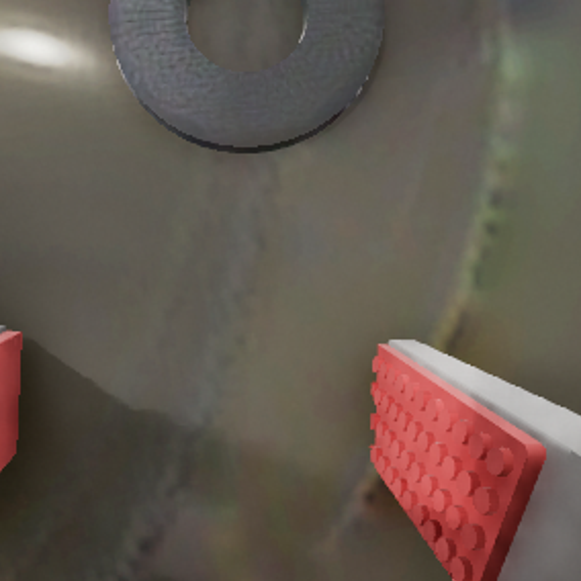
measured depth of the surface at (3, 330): 0.077m
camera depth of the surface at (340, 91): 0.105m
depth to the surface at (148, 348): 0.083m
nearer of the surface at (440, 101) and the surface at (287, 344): The surface at (287, 344)
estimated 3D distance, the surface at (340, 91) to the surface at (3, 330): 0.079m
